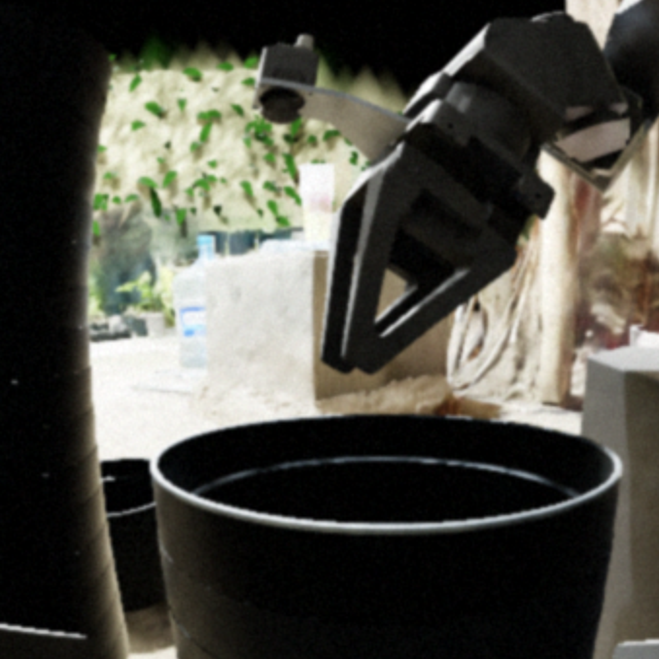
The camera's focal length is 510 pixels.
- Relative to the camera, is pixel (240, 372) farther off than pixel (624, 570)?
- Yes
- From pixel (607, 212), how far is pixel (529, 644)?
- approx 1273 mm
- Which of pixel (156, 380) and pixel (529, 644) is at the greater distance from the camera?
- Pixel (156, 380).
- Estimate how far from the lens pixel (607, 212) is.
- 1121 mm or so.
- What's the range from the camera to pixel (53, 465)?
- The camera is 185 mm from pixel (53, 465).
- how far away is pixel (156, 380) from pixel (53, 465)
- Estimated: 1377 mm.
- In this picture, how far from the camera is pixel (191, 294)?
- Somewhere near 1674 mm.
